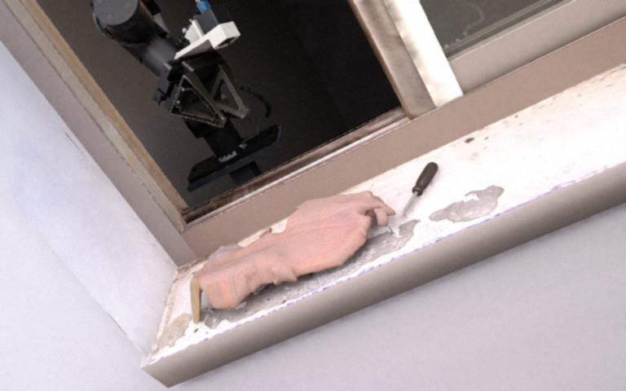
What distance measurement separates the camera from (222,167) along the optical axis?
1.276m

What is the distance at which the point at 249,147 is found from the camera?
49.98 inches

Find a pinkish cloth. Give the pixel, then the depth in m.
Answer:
(221,279), 0.791 m

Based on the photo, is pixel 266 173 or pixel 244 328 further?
pixel 266 173

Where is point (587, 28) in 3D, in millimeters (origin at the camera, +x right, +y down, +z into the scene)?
(343, -209, 822)

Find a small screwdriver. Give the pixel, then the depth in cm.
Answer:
(422, 182), 82.0 cm

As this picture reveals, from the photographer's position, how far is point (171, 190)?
1.014m

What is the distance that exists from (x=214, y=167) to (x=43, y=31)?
1.479 ft

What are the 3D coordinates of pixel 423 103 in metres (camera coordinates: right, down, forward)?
(0.152, -0.126, 0.905)

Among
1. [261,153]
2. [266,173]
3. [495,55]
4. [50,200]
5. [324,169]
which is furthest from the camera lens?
[261,153]

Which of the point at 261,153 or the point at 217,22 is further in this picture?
the point at 261,153

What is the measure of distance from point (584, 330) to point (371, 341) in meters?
0.267

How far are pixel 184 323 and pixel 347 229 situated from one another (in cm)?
25.6

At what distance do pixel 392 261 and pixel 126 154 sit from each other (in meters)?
0.432

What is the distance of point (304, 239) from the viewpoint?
804 mm

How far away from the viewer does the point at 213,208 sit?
101.7 centimetres

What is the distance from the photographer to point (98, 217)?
34.05 inches

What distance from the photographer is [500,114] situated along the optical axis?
0.867m

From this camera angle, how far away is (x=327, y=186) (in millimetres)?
926
